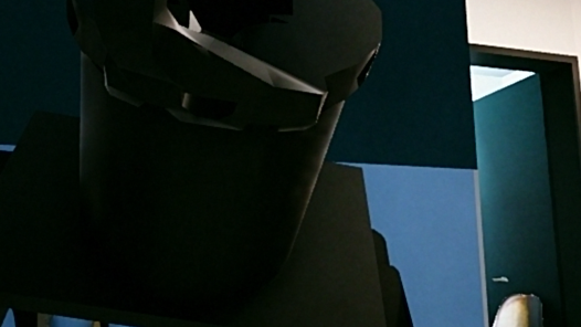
What's the z-distance of pixel (50,250) from the camera, in inches? Number only. 5.5
What's the z-distance of pixel (107,211) from the camera, in inches? Number only. 5.0
What's the z-distance of pixel (439,29) from the camera, in inches? Number only. 26.4
What's the z-distance of pixel (413,90) from the camera, in inches? Number only. 25.4
What's the z-distance of pixel (462,73) from the camera, in inches? Number only. 26.5
What's the z-distance of pixel (93,141) from the camera, in inches? Number only. 4.7
depth from camera for pixel (102,283)
I need it in inches. Number only. 5.4
